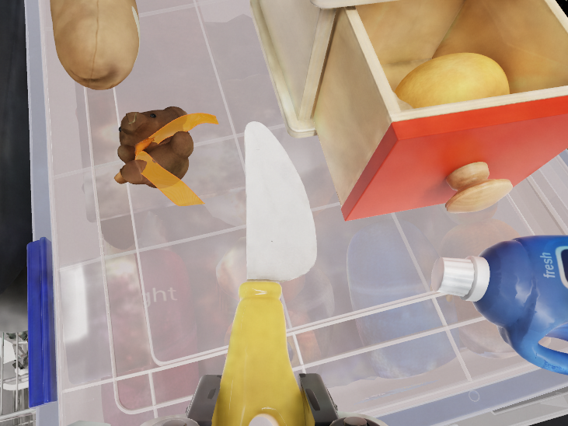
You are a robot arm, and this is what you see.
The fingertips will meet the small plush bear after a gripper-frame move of 7 centimeters to the left, 11 centimeters up and 12 centimeters forward.
